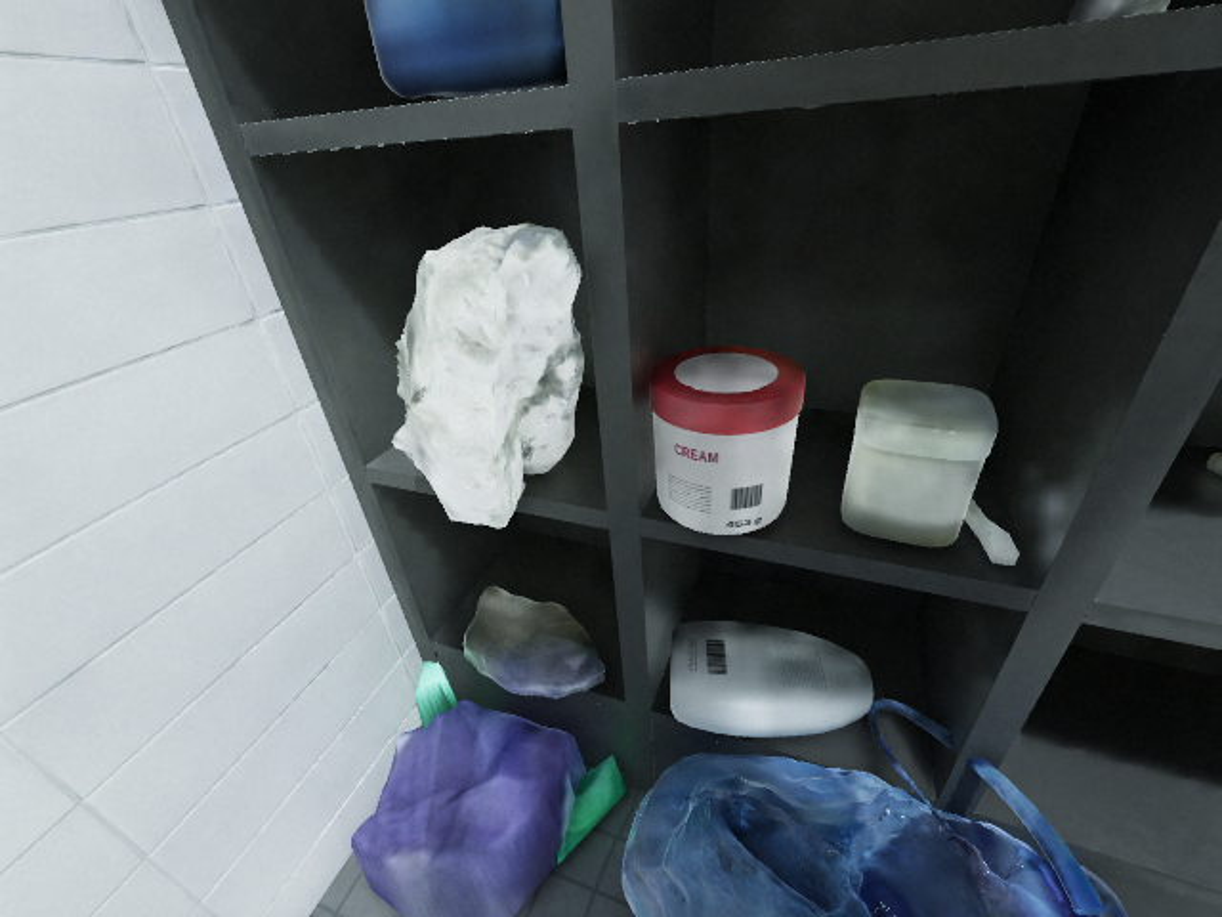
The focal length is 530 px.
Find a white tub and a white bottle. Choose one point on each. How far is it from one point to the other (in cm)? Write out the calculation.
White tub: pixel (724, 478), depth: about 31.9 cm
White bottle: pixel (728, 677), depth: about 45.7 cm
Difference in the image plane: about 17.9 cm
Depth difference = 45.7 - 31.9 = 13.8 cm
Total distance = sqrt(difference in the image plane^2 + depth difference^2) = sqrt(17.9^2 + 13.8^2) = 22.6 cm
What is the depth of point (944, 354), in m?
0.43
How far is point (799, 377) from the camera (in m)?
0.32
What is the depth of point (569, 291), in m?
0.28
